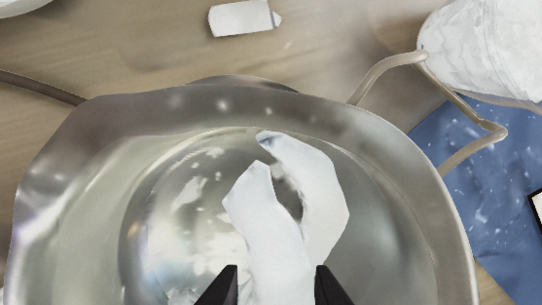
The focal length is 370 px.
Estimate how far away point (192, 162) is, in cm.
14.8
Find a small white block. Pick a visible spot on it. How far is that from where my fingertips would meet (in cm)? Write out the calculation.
Where the fingertips would meet: pixel (276, 281), depth ≈ 10.7 cm
Small white block: pixel (237, 23), depth ≈ 22.7 cm
Ahead = object depth − fingertip depth = 22.7 − 10.7 = 12.0 cm
Right of the fingertips ≈ -3.2 cm
Down from the fingertips ≈ -10.8 cm
Straight-line distance = √(ahead² + right² + down²) = √(12.0² + (-3.2)² + (-10.8)²) = 16.5 cm
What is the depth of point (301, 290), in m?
0.099
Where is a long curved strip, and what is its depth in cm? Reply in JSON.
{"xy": [316, 202], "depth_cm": 13.9}
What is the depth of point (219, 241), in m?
0.158
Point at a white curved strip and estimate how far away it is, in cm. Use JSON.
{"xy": [287, 291], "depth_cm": 9.9}
